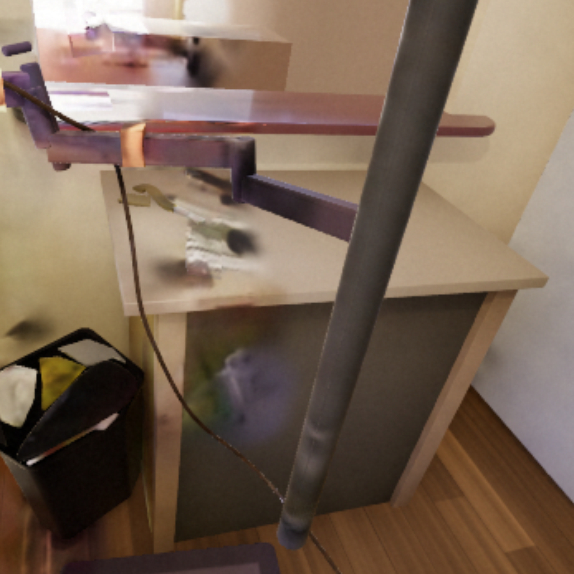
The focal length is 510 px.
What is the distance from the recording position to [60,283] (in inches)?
60.09

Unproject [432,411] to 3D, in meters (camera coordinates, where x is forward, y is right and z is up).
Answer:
(1.511, 0.400, -0.366)

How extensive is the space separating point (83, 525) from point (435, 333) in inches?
44.60

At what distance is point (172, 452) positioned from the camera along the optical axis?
1209mm

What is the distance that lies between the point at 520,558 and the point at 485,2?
1653 millimetres

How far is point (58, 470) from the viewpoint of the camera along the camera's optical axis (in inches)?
43.99

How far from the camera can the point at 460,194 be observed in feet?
6.213

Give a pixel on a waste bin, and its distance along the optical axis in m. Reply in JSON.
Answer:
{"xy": [93, 462], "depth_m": 1.223}

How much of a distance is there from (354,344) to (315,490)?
0.633ft

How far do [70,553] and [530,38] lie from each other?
2.009 metres

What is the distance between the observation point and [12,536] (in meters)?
1.385

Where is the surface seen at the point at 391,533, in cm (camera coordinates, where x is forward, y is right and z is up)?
(165.1, 31.7, -79.6)

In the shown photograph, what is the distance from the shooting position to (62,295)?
1.550 m

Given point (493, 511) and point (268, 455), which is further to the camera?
point (493, 511)

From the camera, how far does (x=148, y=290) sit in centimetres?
95.2

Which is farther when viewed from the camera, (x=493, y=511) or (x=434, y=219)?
(x=493, y=511)

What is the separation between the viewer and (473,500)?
5.979 feet
